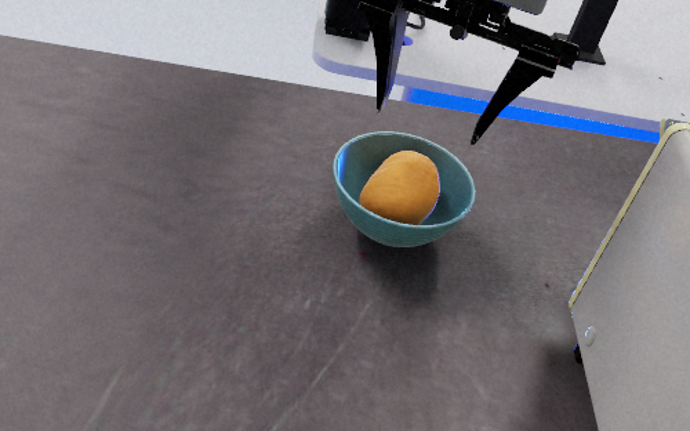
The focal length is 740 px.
Prompt: I need the actual distance from the point at (69, 71) to the point at (469, 368), not the on-screen one.
A. 1180 mm
B. 747 mm
C. 473 mm
Response: C

Prompt: The point at (181, 209) from the point at (653, 203), distance?
A. 361 mm
B. 740 mm
Response: A

Prompt: Find the distance between the point at (396, 270) and the camera.
A. 1545 mm
B. 609 mm
C. 970 mm
D. 382 mm
Response: B

